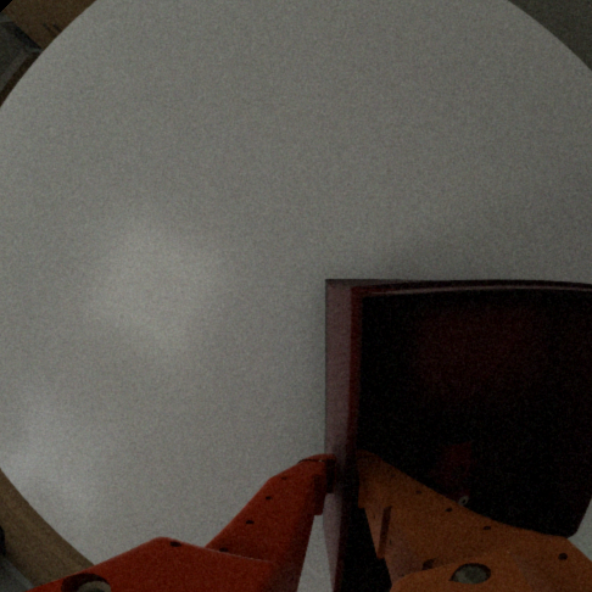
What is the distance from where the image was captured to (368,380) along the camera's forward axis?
11.6 cm

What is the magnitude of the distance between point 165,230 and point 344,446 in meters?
0.135

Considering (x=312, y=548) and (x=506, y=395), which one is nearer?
(x=506, y=395)

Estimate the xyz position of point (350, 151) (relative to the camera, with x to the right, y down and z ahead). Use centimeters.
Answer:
(2.8, -7.7, 14.4)

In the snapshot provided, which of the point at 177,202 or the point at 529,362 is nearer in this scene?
the point at 529,362

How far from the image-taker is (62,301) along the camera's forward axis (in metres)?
0.148

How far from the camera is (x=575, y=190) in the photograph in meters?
0.137

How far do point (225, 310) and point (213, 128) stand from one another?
10.4cm

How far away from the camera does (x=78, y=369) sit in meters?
0.146

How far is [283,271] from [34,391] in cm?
19.8

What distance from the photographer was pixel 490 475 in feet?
0.365

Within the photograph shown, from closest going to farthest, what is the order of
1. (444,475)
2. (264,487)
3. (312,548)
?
(264,487) → (444,475) → (312,548)

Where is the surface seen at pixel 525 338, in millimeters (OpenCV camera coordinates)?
(112, 19, 113)

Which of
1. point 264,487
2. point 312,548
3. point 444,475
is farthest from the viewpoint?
point 312,548

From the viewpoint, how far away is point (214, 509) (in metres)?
0.139

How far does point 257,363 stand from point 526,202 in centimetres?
18.5

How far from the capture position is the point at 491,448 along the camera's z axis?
11.2cm

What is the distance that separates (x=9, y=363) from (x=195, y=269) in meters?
0.182

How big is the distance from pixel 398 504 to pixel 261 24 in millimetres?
263

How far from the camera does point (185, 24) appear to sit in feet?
0.504

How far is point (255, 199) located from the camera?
14.5 centimetres

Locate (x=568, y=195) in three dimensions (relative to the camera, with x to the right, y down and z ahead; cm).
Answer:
(18.8, -7.5, 13.7)

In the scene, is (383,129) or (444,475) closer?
(444,475)
